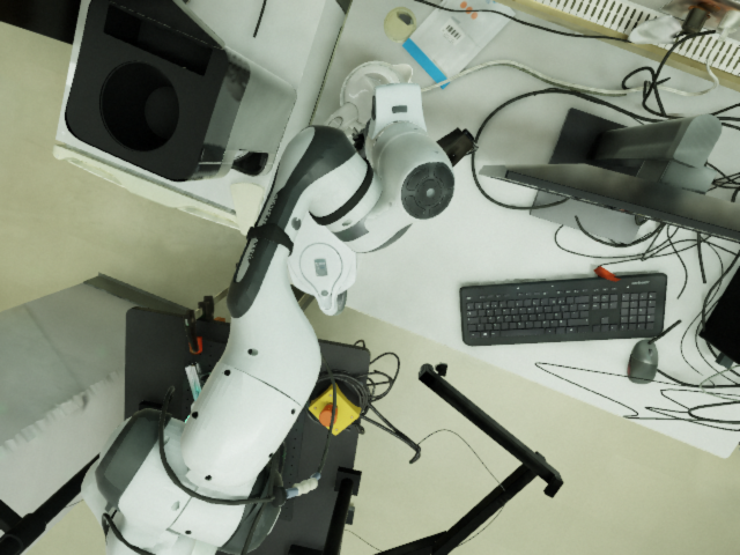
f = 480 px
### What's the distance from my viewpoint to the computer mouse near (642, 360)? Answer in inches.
43.9

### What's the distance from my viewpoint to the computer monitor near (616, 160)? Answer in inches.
34.9

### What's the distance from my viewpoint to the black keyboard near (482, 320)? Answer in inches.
45.3

